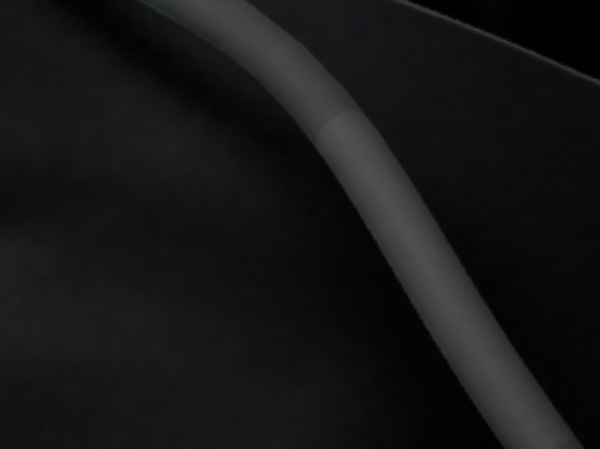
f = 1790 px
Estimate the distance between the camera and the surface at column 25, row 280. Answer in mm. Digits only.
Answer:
281
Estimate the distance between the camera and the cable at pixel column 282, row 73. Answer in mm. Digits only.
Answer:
246
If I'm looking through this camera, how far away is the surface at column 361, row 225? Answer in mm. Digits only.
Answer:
282
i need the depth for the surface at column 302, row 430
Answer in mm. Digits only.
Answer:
264
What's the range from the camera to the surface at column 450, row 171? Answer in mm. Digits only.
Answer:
287
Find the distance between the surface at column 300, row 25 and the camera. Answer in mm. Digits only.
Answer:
307
